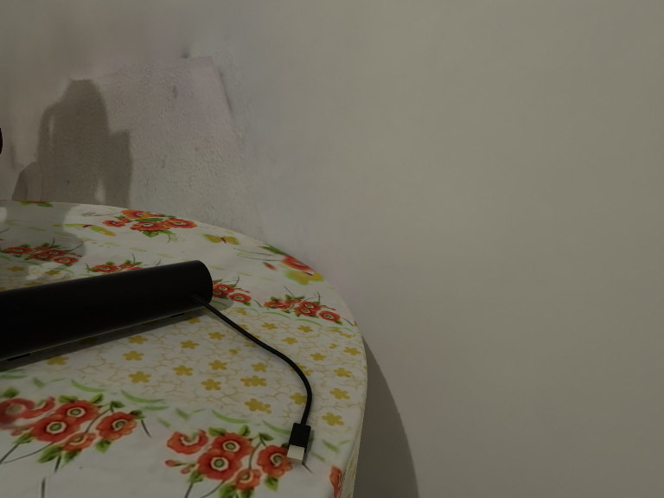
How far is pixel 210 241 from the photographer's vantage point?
2.407 feet

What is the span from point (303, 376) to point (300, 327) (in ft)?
0.348

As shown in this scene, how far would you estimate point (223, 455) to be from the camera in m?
0.295

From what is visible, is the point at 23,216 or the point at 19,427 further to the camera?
the point at 23,216

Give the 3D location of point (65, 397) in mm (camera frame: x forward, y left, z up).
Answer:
(320, 217, -121)

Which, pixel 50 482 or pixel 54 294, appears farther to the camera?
pixel 54 294

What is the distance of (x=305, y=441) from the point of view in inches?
12.22

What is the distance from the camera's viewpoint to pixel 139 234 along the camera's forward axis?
27.66 inches

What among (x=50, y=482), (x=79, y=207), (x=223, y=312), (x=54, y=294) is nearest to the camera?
(x=50, y=482)

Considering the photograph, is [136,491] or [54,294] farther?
[54,294]

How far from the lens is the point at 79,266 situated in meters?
0.544

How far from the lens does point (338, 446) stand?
32.2cm

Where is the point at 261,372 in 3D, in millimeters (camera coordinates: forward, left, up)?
(396, 71, -124)

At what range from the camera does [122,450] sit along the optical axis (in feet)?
0.931

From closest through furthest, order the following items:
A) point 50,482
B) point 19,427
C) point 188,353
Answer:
point 50,482 < point 19,427 < point 188,353

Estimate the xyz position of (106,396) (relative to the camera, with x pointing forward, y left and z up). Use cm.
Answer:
(32.9, 18.9, -12.3)

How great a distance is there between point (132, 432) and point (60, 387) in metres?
0.084

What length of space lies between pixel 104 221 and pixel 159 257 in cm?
19.9

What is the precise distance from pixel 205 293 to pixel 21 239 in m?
0.350

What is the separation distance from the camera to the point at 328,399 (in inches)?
14.77

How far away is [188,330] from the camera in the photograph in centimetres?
44.3

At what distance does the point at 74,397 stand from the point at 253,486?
0.555 ft

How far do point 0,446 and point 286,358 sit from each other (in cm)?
23.3
